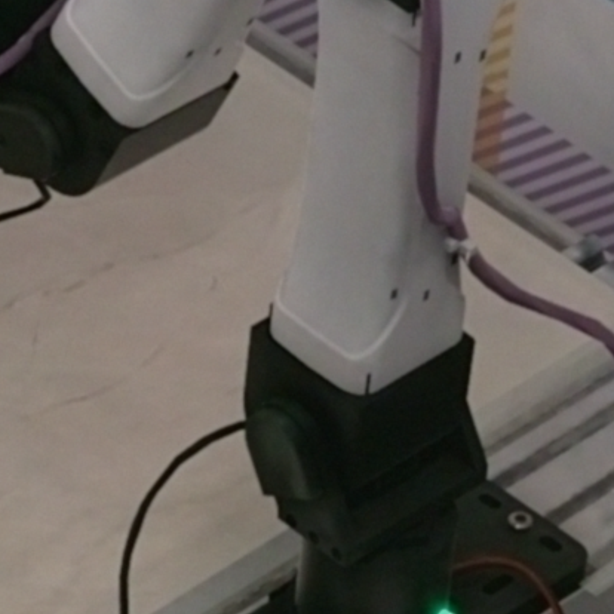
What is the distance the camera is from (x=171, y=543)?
98.01 inches

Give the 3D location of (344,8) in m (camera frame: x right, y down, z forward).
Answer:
(0.014, -0.112, 2.244)

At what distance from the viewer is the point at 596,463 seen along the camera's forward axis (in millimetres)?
2551

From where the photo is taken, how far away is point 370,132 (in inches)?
89.62

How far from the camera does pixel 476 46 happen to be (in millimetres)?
2263

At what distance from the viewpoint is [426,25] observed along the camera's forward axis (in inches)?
86.15

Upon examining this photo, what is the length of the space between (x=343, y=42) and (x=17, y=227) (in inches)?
16.14

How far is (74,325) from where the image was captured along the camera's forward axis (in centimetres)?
259.2

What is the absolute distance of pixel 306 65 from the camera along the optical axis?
2.83m

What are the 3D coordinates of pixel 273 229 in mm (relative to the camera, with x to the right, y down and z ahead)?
(-15, -34, 2653)

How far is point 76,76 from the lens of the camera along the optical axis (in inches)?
93.89

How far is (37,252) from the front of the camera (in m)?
2.63

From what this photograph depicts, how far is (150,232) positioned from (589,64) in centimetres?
22.0

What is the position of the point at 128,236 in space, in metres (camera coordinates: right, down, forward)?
(-0.079, -0.031, 2.642)
